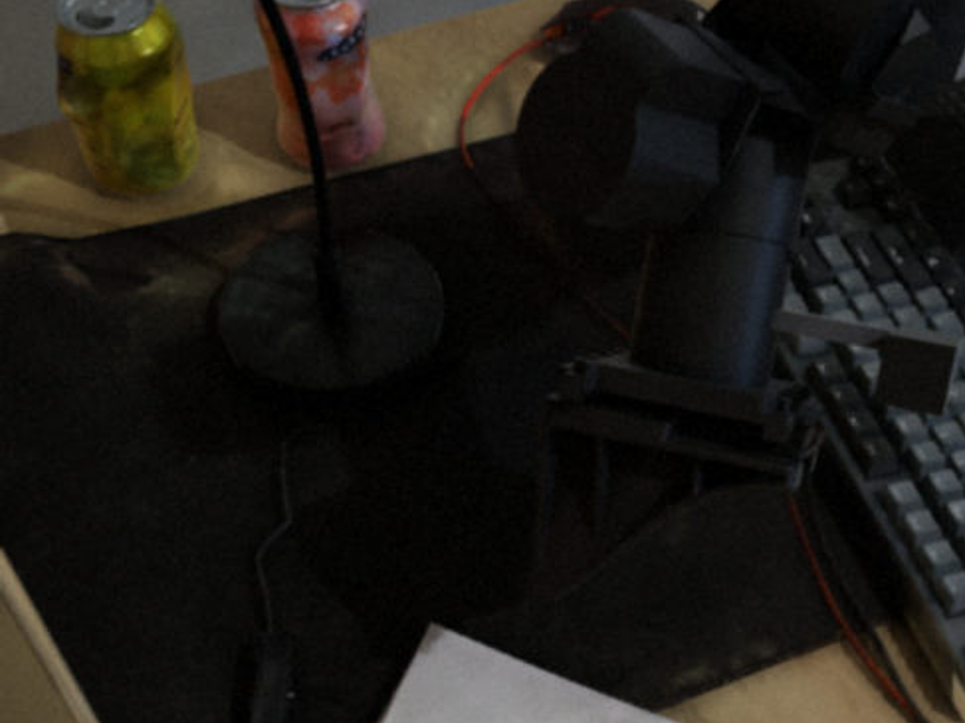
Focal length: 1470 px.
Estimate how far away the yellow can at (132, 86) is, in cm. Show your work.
True size: about 7.6 cm
Endpoints: (57, 96), (189, 80)
Apparent size = sqrt((189 - 57)^2 + (96 - 80)^2) = 133 px
Depth = focal length * true size / apparent size = 1470 * 7.6 / 133 = 84.0 cm
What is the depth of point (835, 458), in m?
0.761
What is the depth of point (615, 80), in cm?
48.8
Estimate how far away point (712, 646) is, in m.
0.712
